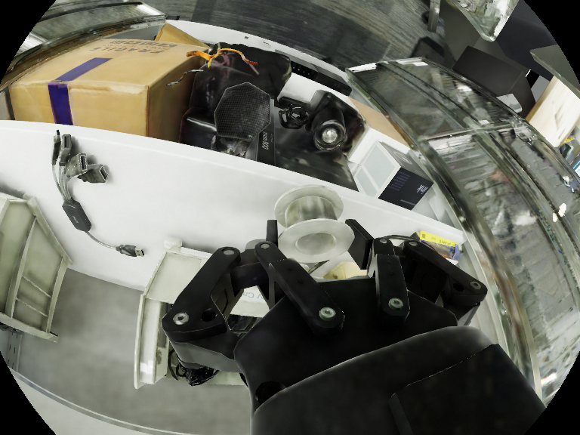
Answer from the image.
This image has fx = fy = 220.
In the comparison between pixel (208, 75) and the spool @ (318, 236), the closer to the camera is the spool @ (318, 236).
The black appliance @ (340, 123) sits 40 centimeters from the camera.
The distance between the lens and the usb hub @ (77, 217) is 18 centimeters.
The image puts pixel (381, 252) at a depth of 11 centimeters.
Checking pixel (192, 298) against pixel (261, 85), the farther from the camera turns out to be pixel (261, 85).
The depth at pixel (377, 147) is 42 centimeters.
The depth of pixel (503, 209) is 26 centimeters.
